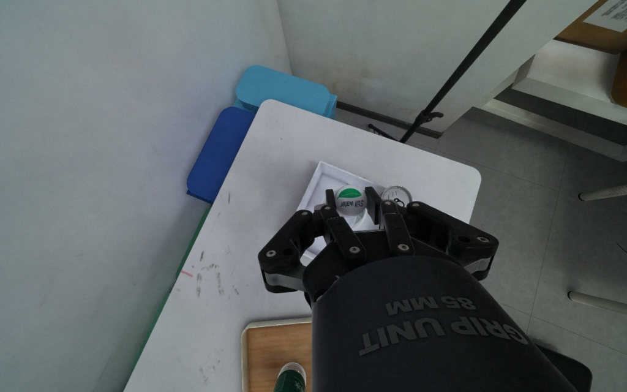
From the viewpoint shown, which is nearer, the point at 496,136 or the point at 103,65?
the point at 103,65

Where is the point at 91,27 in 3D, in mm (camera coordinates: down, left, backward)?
(-251, 331, -305)

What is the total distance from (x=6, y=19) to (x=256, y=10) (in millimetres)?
554

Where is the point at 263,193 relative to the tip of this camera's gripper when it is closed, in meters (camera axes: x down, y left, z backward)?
(-0.008, 0.163, -0.311)

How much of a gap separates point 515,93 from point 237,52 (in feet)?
4.569

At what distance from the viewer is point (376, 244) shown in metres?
0.122

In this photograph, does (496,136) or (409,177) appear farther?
(496,136)

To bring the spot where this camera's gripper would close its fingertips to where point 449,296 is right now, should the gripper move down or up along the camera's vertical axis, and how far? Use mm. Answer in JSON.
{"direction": "down", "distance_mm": 28}

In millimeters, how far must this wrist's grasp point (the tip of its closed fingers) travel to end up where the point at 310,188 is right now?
249

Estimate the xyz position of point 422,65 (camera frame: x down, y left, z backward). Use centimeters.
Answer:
(-46.0, -38.6, -72.3)

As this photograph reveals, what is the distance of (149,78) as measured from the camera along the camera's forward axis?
1.333 feet

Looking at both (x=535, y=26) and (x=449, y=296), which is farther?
(x=535, y=26)

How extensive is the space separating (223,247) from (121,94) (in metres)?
0.362

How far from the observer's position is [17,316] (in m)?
0.348

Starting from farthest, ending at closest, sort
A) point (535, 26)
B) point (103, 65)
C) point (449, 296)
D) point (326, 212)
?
point (535, 26) > point (103, 65) > point (326, 212) > point (449, 296)

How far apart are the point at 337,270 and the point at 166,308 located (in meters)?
0.570

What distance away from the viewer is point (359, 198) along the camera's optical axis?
0.196 metres

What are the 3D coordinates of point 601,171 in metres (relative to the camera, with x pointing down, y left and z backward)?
(-0.118, -1.403, -0.996)

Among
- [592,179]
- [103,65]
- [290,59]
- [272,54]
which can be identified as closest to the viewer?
[103,65]

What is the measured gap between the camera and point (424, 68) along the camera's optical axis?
0.730 metres

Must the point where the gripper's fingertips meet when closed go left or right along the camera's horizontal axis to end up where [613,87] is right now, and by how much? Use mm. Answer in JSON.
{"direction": "right", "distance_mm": 828}

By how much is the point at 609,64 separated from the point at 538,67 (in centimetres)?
20.2

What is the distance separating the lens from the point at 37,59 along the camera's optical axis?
26.9 centimetres

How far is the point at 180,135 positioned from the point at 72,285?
38.3cm

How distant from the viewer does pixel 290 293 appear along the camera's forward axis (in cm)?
47.6

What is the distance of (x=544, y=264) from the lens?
3.083ft

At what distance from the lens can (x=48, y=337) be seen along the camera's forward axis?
1.332ft
